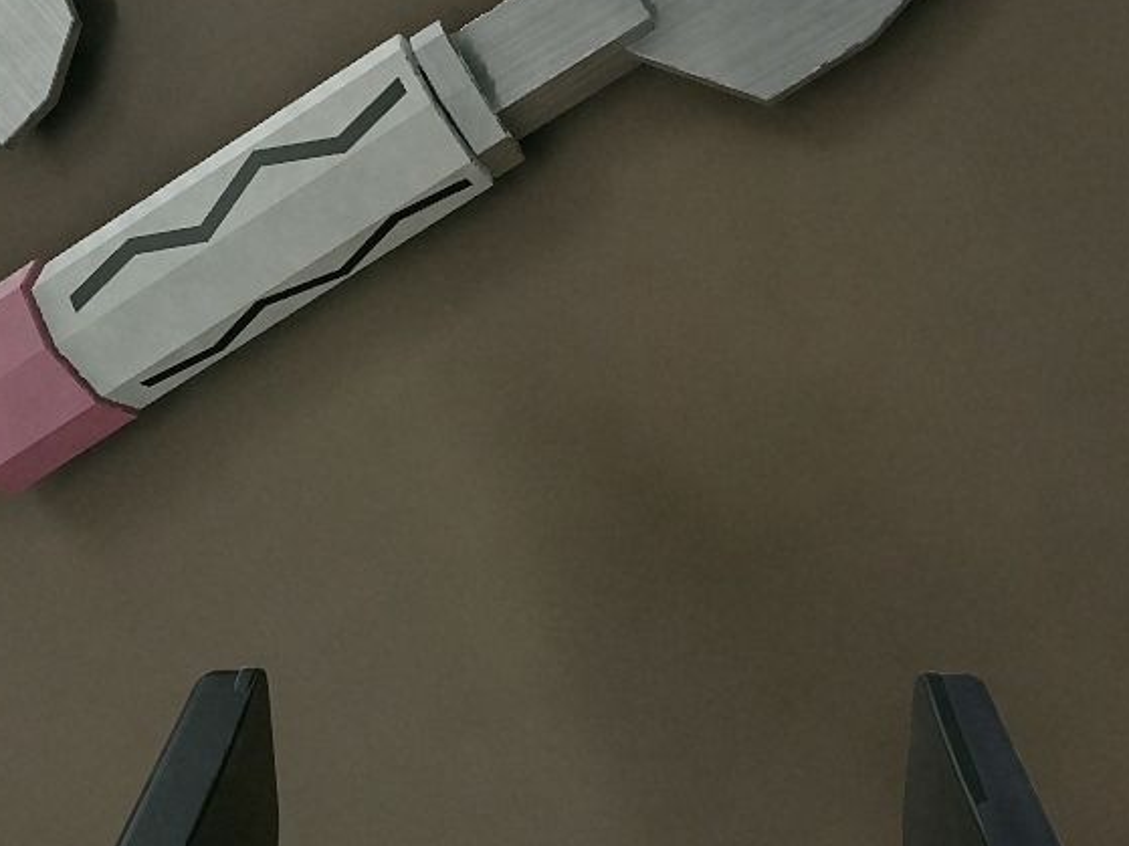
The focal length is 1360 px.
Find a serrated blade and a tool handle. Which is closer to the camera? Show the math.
Serrated blade: at (25, 45), depth ~ 24.5 cm
Tool handle: at (312, 162), depth ~ 20.6 cm
Compare the depths: 20.6 < 24.5
Answer: tool handle
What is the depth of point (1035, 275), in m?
0.201
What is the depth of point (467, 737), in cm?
20.4
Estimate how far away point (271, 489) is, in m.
0.225
